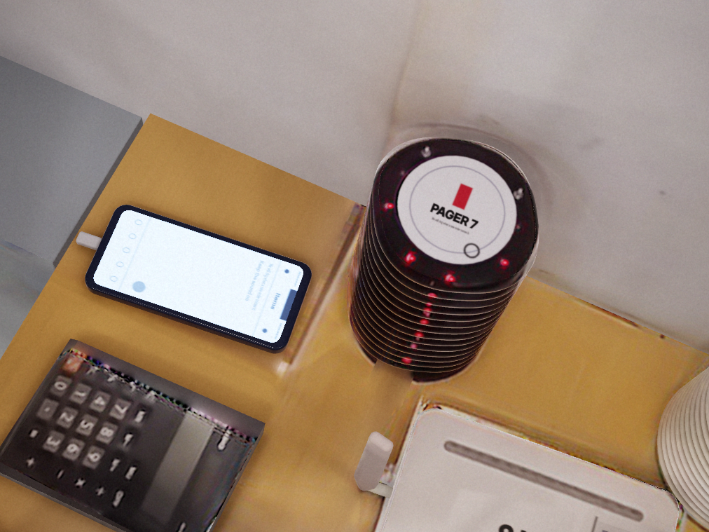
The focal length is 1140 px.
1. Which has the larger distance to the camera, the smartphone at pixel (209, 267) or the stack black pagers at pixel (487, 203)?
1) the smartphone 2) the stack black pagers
1
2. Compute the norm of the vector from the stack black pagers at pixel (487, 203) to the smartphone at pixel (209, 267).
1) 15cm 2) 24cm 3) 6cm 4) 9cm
2
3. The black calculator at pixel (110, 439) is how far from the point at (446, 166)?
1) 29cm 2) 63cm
1
